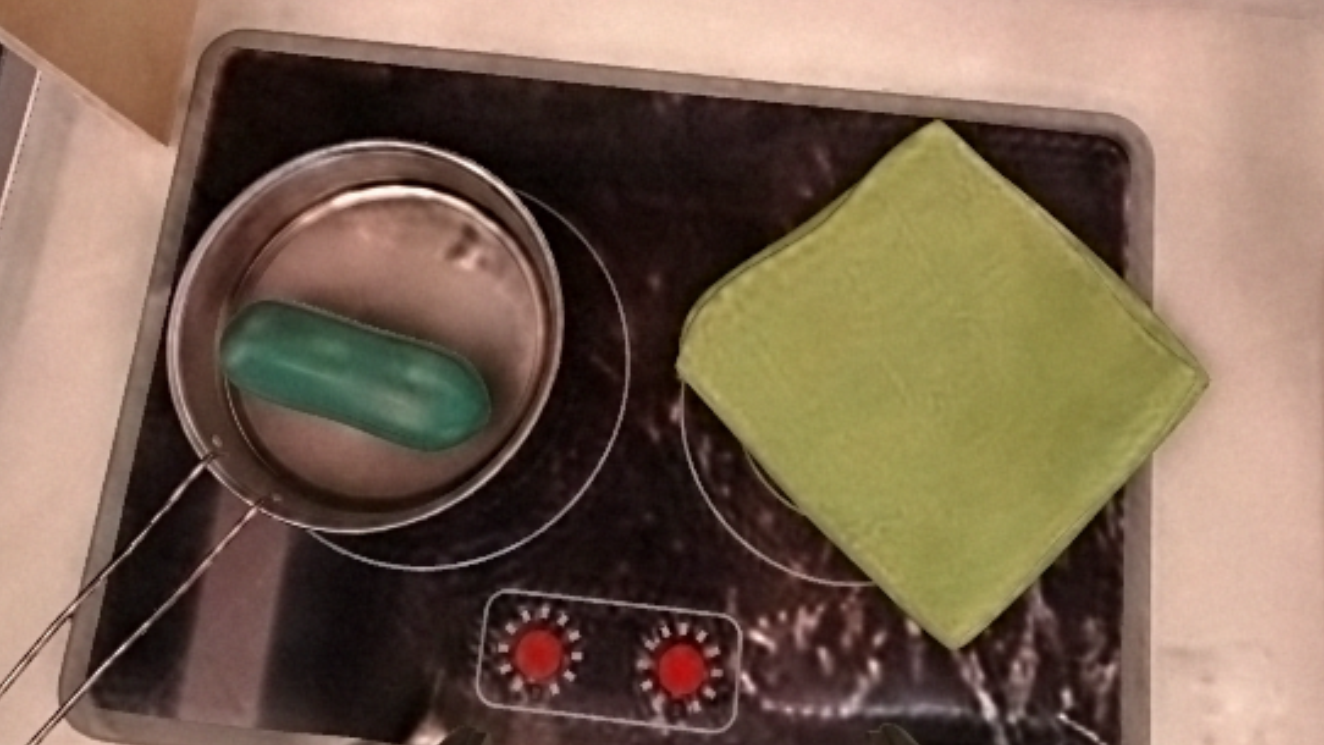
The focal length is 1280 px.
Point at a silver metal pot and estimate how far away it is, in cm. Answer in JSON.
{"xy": [450, 272], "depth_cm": 35.7}
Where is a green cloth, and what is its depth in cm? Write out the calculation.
Pixel: (941, 404)
Edges: (796, 229), (1089, 522)
Size in pixels = √((1089 - 796)² + (522 - 229)²) = 414 px
Actual size ≈ 10.7 cm
Distance = focal length · actual size / size in pixels = 1280 · 10.7 / 414 = 33.1 cm
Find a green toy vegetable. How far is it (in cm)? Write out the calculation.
Pixel: (433, 401)
Edges: (222, 331), (488, 417)
Size in pixels = √((488 - 222)² + (417 - 331)²) = 280 px
Actual size ≈ 7.1 cm
Distance = focal length · actual size / size in pixels = 1280 · 7.1 / 280 = 32.5 cm
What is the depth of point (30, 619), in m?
0.338
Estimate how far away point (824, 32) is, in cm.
38.1
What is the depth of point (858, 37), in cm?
38.1
